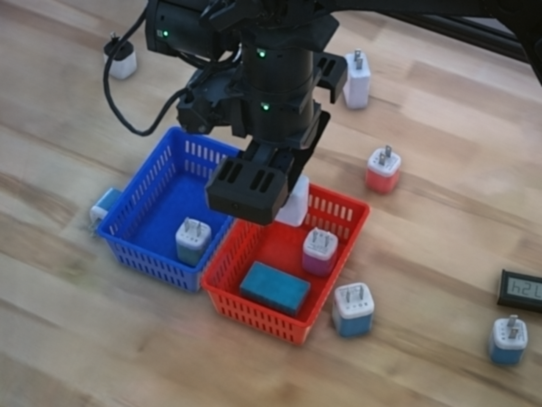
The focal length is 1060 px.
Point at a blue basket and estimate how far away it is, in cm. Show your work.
Location: (189, 194)
Edges: (140, 271), (213, 139)
Span in pixels = √((213 - 140)² + (271 - 139)²) = 151 px
Physical span ≈ 15.2 cm
Distance from the camera = focal length × physical span / span in pixels = 1060 × 15.2 / 151 = 106.7 cm
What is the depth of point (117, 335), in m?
0.989
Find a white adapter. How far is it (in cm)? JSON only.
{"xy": [356, 88], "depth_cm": 114.4}
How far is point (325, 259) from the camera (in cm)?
100.5
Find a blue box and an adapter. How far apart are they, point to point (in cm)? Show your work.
Blue box: pixel (273, 280), depth ≈ 100.7 cm
Adapter: pixel (359, 317), depth ≈ 96.4 cm
Gap across the image ≈ 8.3 cm
Depth gap = 100.7 - 96.4 = 4.3 cm
Total distance = √(gap across the image² + depth gap²) = √(8.3² + 4.3²) = 9.3 cm
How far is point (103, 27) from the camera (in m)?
1.248
